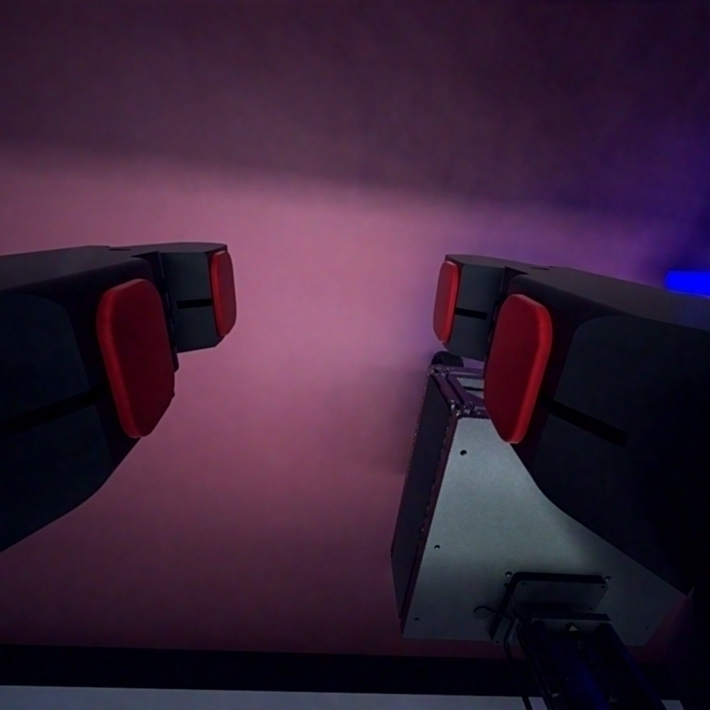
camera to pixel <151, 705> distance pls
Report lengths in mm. ~1172 mm
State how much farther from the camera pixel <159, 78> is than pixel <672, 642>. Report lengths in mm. ~590 mm
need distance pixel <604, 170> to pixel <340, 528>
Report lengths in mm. ~1216 mm
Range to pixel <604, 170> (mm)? ~713 mm
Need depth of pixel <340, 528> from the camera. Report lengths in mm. ~1095 mm
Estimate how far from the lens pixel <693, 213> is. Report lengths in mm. ~750 mm
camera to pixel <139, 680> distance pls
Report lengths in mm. ~1225 mm
